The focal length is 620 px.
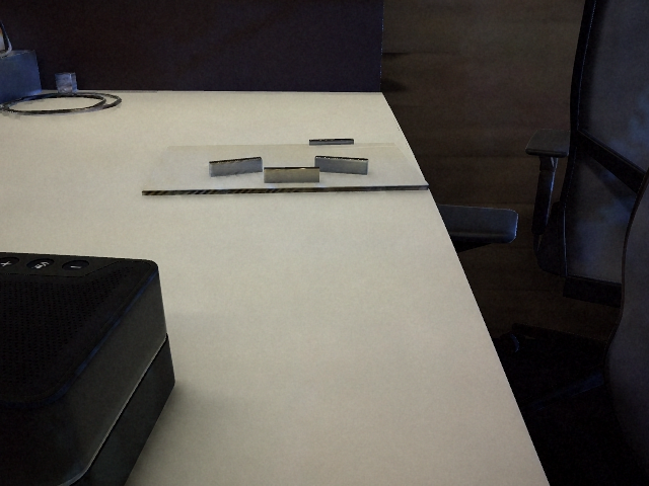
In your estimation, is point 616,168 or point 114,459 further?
point 616,168

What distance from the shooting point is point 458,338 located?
381mm

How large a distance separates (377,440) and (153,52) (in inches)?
44.49

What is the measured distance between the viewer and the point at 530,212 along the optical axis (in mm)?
1678

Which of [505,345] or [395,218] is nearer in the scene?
[395,218]

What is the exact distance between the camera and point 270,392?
328 mm

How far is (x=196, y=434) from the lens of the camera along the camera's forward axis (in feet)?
0.972

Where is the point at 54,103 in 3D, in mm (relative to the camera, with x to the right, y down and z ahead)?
(-494, -255, 1125)

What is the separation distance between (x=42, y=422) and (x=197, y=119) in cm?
83.7

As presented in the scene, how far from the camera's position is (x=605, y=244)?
1.203 metres

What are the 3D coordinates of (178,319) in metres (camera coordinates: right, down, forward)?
(-0.094, 0.049, 0.399)

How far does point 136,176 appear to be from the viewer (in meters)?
0.697

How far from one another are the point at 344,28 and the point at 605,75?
48.8 cm

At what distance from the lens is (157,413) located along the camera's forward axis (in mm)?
301

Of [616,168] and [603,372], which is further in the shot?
[616,168]

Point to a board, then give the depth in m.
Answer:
(189, 162), 0.730 m

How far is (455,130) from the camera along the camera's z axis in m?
1.597

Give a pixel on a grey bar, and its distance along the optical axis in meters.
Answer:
(240,164), 0.682 meters

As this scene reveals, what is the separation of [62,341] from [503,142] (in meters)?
1.509
